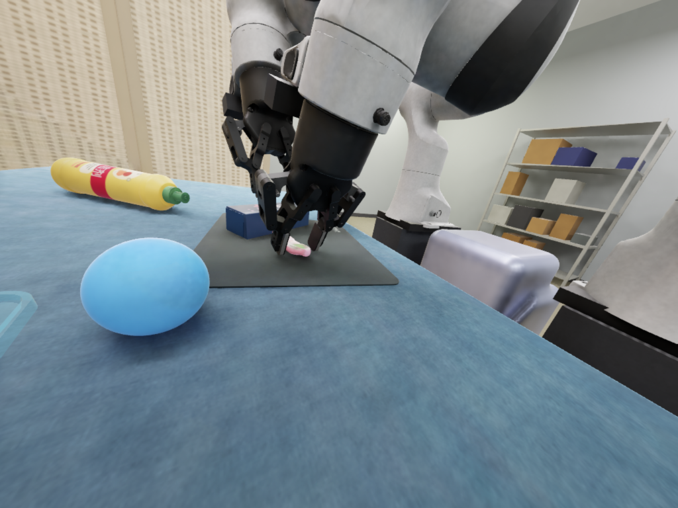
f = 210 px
Out of the blue ball at (166, 278) and the yellow bottle at (144, 196), which is closer in?
blue ball
How far from the camera would you say the spot at (209, 243) is? Measure in cm. A rough figure will do. Just the number.
29
Which one is less deep in the scene, the spot at (665, 386) or the spot at (313, 447)?
spot at (313, 447)
Depth to the spot at (183, 82), please. Measure in cm. A rough figure will do. Just the number.
81
